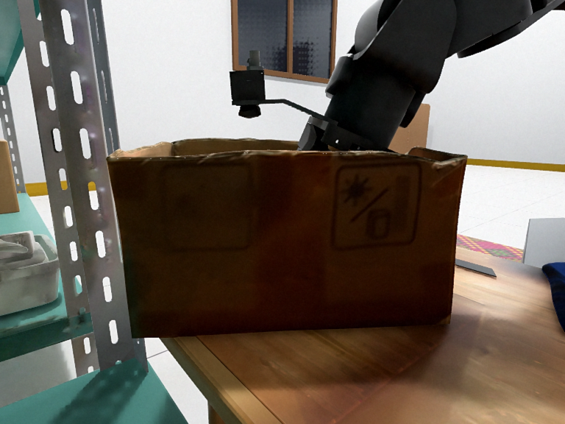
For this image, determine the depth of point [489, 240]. 1430 millimeters
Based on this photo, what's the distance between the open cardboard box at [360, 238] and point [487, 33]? 161 millimeters
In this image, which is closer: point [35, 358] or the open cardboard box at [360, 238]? the open cardboard box at [360, 238]
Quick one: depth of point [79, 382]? 344 millimeters
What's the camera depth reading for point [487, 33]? 225 millimeters
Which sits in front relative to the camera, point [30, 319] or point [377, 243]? point [377, 243]
